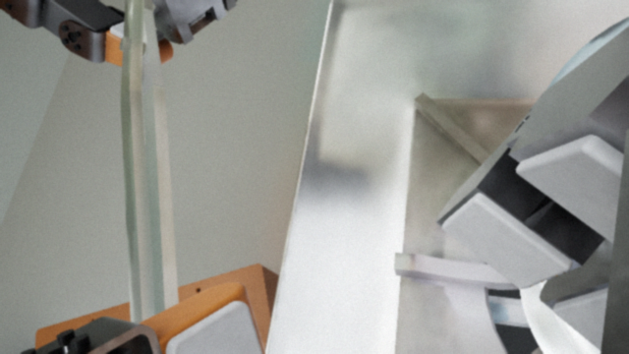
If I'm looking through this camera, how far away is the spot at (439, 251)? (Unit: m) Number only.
0.463
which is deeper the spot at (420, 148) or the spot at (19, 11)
spot at (420, 148)
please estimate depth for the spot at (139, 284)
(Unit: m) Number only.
0.216
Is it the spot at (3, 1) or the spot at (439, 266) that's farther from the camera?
spot at (439, 266)
